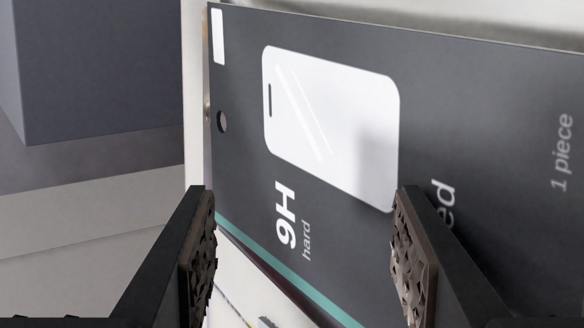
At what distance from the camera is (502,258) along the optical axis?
0.16 metres

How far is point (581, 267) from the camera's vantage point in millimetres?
138

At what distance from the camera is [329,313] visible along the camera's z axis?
9.24 inches

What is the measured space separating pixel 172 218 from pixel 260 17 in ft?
0.36

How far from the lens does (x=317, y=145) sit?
0.22m

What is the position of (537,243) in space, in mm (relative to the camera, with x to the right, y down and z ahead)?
(55, 18, 147)

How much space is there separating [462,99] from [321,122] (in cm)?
6.4

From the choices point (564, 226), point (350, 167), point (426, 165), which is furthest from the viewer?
point (350, 167)

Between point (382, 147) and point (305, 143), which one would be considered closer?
point (382, 147)

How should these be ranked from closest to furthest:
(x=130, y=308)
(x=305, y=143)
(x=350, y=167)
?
(x=130, y=308)
(x=350, y=167)
(x=305, y=143)

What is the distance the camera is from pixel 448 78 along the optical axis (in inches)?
6.38

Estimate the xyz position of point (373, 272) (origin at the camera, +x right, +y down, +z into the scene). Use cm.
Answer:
(2.5, 3.3, 20.3)

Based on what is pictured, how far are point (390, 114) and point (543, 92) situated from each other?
52 millimetres

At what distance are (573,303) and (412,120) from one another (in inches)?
2.41

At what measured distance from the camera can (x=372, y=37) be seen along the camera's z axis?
0.18m

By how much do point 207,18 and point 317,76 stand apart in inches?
3.35

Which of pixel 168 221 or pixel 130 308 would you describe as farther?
pixel 168 221

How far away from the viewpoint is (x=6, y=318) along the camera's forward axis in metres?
0.10

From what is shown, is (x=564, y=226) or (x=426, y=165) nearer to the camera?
(x=564, y=226)

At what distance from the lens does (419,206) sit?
0.16m

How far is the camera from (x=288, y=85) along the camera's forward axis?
229 millimetres

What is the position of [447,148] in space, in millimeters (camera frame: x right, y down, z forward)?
(39, -4, 166)

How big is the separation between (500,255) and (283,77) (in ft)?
0.34
